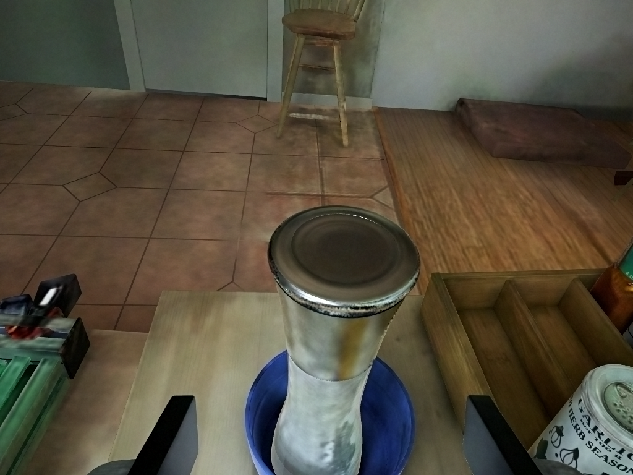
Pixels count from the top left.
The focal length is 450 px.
How far does point <85, 363> sit from point <452, 288> (mm)? Number only. 351
How much more distant from the viewpoint is point <170, 278> than point <19, 426> (mm)? Number only. 1354
Do you think point <85, 363> or point <484, 396> is closer to the camera? point <484, 396>
how far is it point <209, 326> to point <19, 426>
I need it in mm. Number only. 155
How far from the camera would you say point <209, 326> is (mm)? Number only. 390
So is point <476, 354> further from the camera than 900 millimetres, would you say? Answer yes or no. no
depth of point <452, 288>
I need it in mm. Number only. 391
